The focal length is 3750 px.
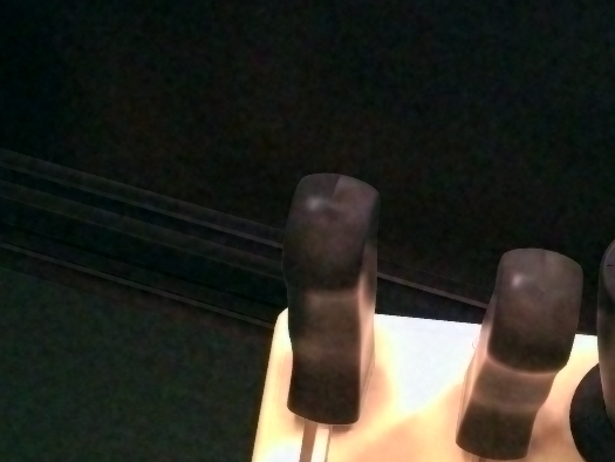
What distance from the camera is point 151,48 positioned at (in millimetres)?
851

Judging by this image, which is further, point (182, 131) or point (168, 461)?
point (182, 131)

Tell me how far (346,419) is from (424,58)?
24.5 centimetres

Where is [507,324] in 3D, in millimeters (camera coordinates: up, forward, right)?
(-13, 533, 28)

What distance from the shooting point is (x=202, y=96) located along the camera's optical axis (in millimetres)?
851

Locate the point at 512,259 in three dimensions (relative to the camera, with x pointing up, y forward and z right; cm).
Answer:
(-0.4, 53.7, 2.9)

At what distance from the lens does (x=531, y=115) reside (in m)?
0.809

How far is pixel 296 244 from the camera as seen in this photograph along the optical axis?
539mm

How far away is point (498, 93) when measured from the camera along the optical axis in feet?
2.661

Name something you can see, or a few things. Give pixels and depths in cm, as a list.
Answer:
- toy kitchen knife (525, 323): 53.2 cm

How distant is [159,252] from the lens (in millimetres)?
844

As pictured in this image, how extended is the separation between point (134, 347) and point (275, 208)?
0.161 feet

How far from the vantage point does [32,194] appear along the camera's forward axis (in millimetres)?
860

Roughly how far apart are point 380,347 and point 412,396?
0.033 ft

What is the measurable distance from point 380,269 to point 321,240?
0.977ft

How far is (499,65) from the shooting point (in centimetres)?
80.8
